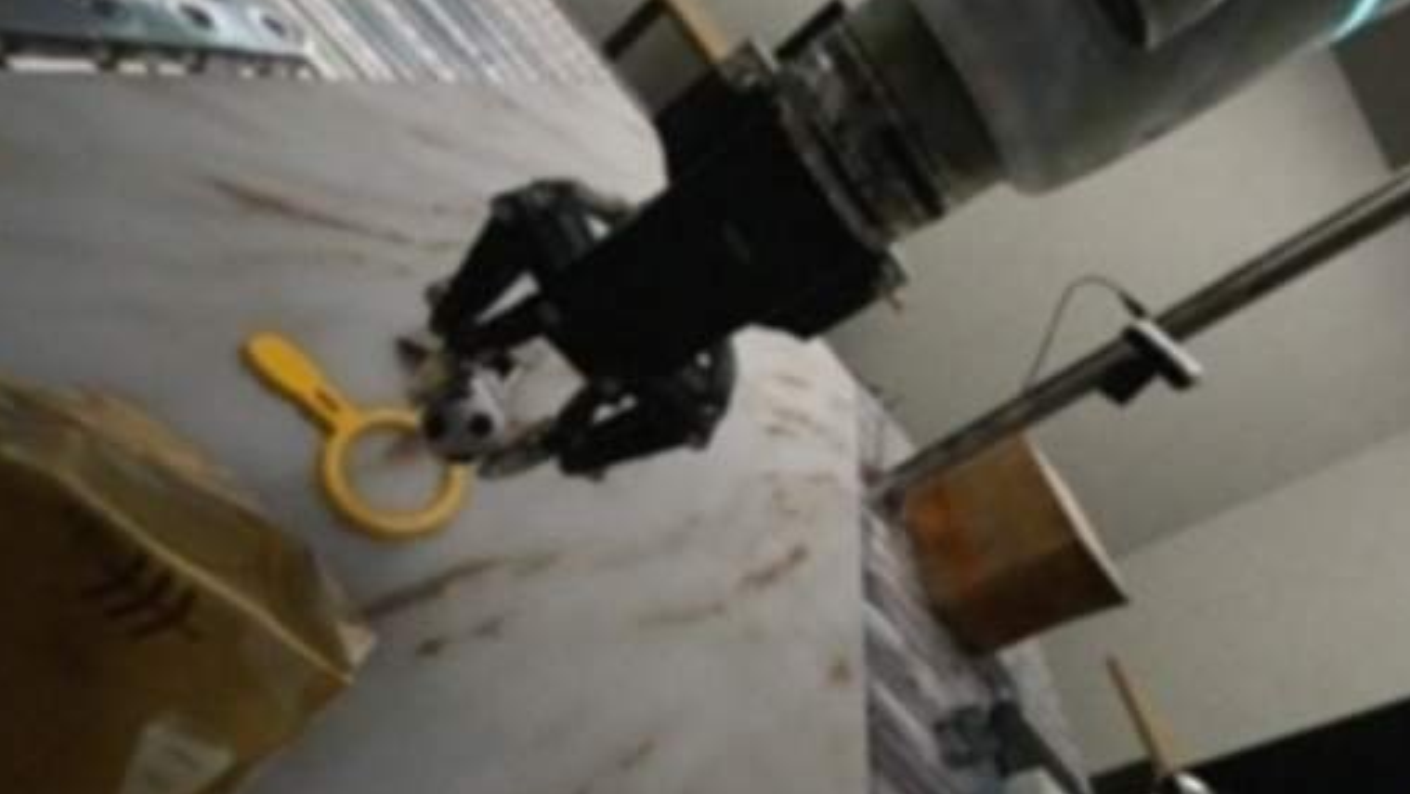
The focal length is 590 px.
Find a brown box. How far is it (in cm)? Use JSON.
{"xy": [973, 519], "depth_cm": 75.5}
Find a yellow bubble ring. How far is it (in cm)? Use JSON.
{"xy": [288, 360], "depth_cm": 26.1}
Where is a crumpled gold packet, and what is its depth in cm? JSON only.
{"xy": [68, 695], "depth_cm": 13.2}
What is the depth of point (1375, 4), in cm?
14.2
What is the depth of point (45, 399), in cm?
15.9
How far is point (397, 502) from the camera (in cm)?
26.8
